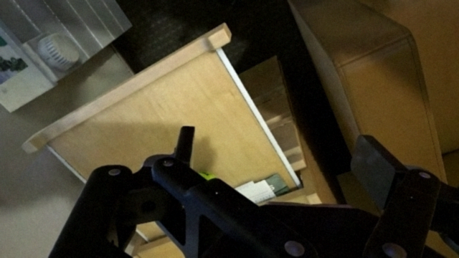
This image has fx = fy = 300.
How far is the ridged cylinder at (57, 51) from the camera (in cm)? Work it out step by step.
True size ≈ 6.5 cm
Edges: (45, 62), (71, 40)
Size in the image = √((71 − 45)² + (62 − 40)²) = 34 px
Distance from the camera = focal length × true size / size in the image = 300 × 6.5 / 34 = 57.4 cm
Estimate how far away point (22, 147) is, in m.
0.483
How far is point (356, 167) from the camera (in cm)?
15.8
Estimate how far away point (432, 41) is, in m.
0.621
